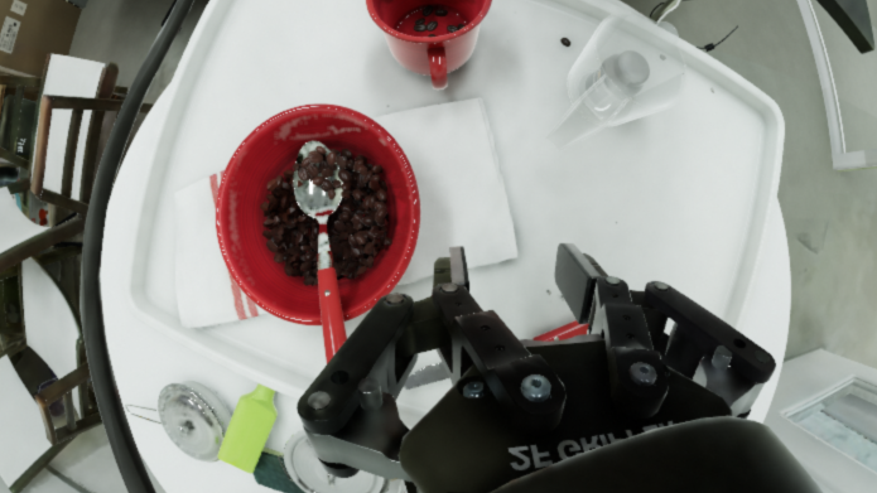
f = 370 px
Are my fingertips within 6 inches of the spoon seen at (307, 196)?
No.
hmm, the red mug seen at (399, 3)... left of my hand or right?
left
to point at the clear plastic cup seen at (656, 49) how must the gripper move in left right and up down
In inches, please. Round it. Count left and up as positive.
[-6, 5]
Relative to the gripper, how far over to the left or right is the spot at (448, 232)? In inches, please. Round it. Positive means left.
1
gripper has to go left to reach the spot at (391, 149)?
Yes.
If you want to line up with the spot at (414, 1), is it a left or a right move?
left
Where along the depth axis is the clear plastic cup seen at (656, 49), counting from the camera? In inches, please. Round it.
10
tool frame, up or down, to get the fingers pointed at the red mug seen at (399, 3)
up
